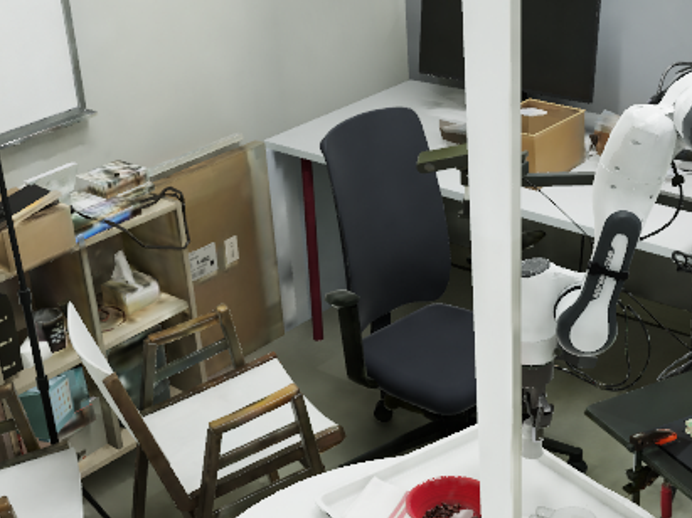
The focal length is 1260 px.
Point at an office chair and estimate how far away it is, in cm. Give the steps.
Position in the image: (409, 256)
Edges: (385, 107), (409, 448)
Apparent size = √((409 - 385)² + (448 - 107)²) = 342 px
True size ≈ 98.6 cm
Depth = focal length · true size / apparent size = 1260 · 98.6 / 342 = 363.3 cm
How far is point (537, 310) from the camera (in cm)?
218.0
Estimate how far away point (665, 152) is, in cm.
202.6
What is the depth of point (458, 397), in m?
3.382
